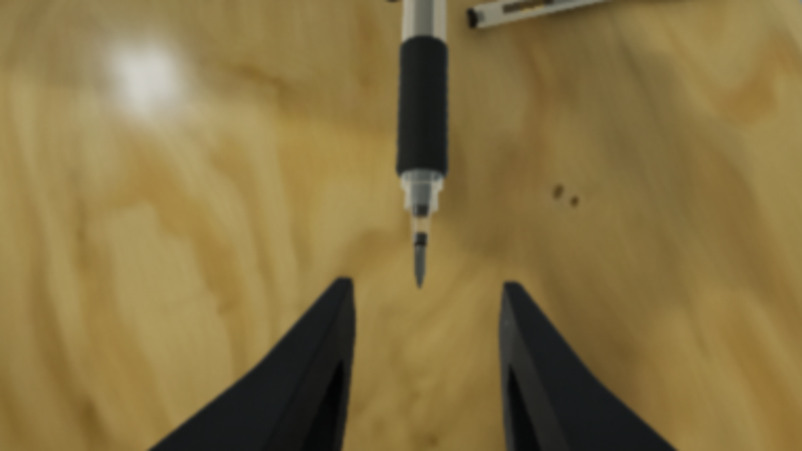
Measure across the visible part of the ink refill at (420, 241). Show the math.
Real size ~ 1.6 cm
Edges: (420, 204), (420, 288)
Apparent size = 288 - 204 = 84 px
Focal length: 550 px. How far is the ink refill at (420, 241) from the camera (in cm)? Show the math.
Depth = focal length * real size / apparent size = 550 * 1.6 / 84 = 10.5 cm
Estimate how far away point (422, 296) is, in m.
0.21
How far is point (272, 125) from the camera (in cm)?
23.5
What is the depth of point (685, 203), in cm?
22.0
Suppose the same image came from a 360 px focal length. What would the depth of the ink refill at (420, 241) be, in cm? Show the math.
Depth = focal length * real size / apparent size = 360 * 1.6 / 84 = 6.9 cm
